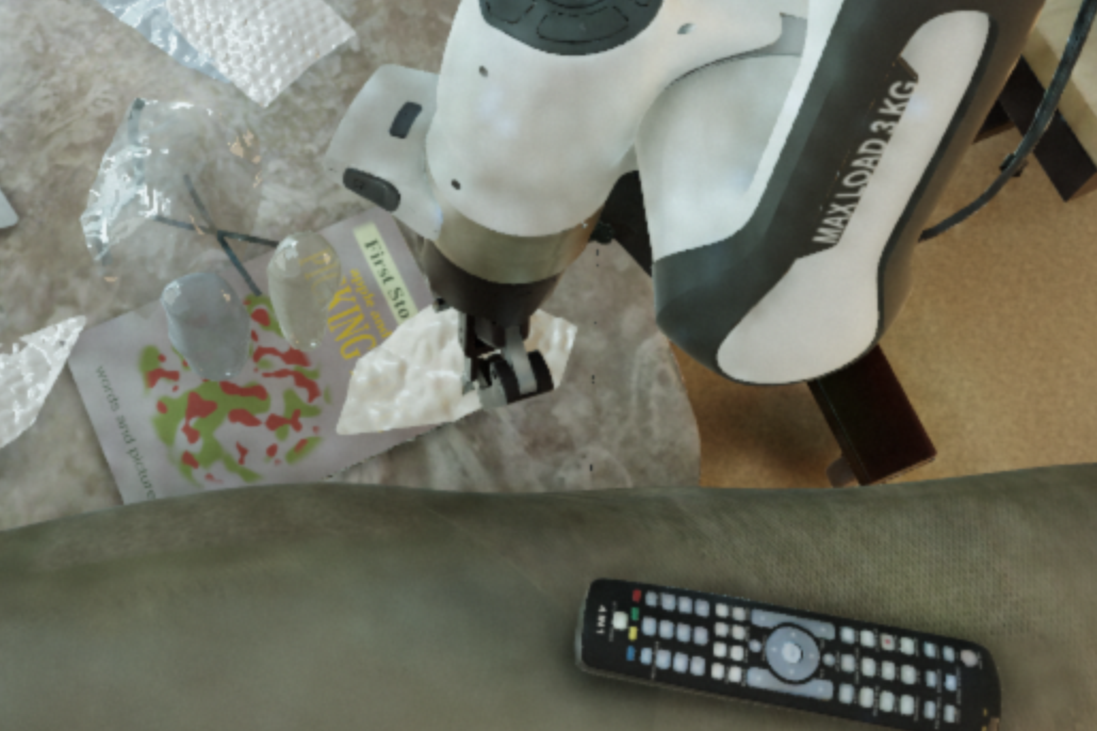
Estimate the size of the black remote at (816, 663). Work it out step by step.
Physical size ≈ 20.4 cm
Opposite edges: (577, 618), (1000, 699)
Size in the image = sqrt((1000 - 577)^2 + (699 - 618)^2) = 431 px
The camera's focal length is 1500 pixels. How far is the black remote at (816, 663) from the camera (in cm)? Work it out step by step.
Distance from the camera = focal length * physical size / size in the image = 1500 * 20.4 / 431 = 71.0 cm
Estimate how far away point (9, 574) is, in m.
0.786
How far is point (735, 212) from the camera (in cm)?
56.0
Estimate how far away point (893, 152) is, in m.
0.498
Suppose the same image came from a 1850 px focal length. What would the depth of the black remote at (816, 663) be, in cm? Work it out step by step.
Distance from the camera = focal length * physical size / size in the image = 1850 * 20.4 / 431 = 87.6 cm
